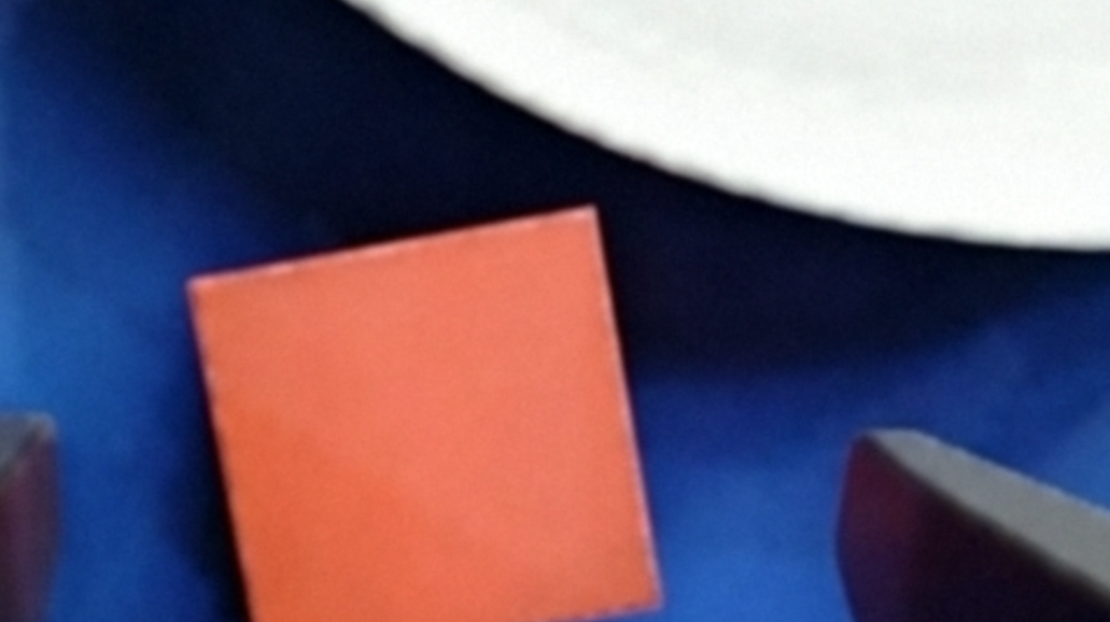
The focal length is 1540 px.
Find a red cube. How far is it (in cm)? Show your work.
Pixel: (402, 511)
Endpoints: (226, 481), (627, 406)
Span in the image = √((627 − 226)² + (481 − 406)²) = 408 px
Real span ≈ 3.0 cm
Depth = focal length × real span ÷ span in the image = 1540 × 3.0 ÷ 408 = 11.3 cm
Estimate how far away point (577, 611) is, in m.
0.12
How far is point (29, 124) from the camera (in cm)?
13.7
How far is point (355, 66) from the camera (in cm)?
13.8
